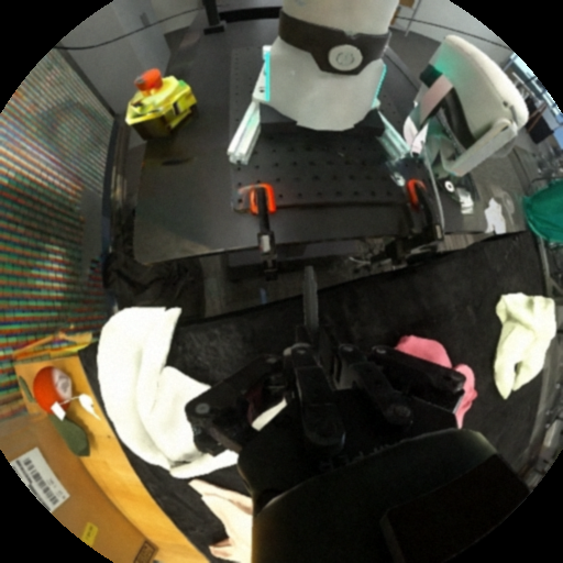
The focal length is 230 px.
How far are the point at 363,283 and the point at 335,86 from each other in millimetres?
229

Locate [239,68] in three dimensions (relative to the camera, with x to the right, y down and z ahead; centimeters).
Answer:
(-8.4, -42.4, 30.2)

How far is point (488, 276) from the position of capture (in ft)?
0.841

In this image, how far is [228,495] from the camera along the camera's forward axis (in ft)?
0.679

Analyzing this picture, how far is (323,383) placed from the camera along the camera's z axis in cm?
7.8

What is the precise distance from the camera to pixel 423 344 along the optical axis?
0.206m

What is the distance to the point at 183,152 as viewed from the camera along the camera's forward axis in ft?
0.960

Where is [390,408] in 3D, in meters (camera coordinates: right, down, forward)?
(0.039, 0.045, 0.065)

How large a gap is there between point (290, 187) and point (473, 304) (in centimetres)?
31.6

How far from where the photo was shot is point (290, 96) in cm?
20.6

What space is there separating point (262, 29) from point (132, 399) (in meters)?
0.882

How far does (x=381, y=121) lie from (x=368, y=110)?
24mm

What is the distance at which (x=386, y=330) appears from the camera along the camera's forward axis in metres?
0.242

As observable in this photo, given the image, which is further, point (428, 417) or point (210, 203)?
point (210, 203)

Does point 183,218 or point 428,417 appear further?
point 183,218

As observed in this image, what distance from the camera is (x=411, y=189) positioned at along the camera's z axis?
0.267 metres

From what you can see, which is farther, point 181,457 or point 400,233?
point 400,233

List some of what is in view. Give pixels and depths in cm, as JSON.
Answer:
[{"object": "pale green cloth", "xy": [517, 345], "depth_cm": 20.7}, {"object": "red plush turnip", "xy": [54, 398], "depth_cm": 17.4}, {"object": "emergency stop button", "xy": [156, 97], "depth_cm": 21.7}]
